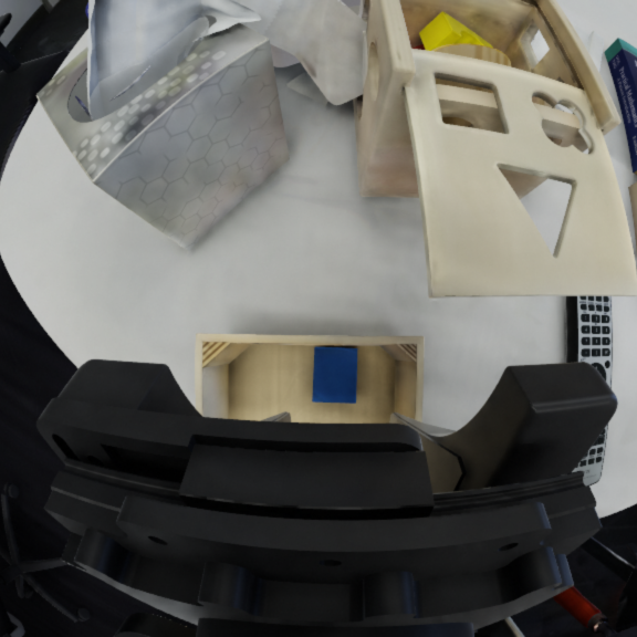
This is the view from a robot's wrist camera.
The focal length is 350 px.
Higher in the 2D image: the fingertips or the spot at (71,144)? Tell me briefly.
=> In the 2D image, the spot at (71,144) appears higher than the fingertips.
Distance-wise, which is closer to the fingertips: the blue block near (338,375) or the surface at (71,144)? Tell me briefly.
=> the blue block near (338,375)
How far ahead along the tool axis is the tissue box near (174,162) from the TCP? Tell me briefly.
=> About 2.8in.
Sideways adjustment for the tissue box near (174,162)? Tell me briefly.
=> Around 3.6in left.
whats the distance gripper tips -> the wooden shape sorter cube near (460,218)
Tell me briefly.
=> About 4.1in.
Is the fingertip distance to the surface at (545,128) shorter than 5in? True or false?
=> false
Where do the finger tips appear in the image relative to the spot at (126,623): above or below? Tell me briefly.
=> The finger tips appear above the spot at (126,623) in the image.
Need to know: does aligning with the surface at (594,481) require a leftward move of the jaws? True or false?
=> false
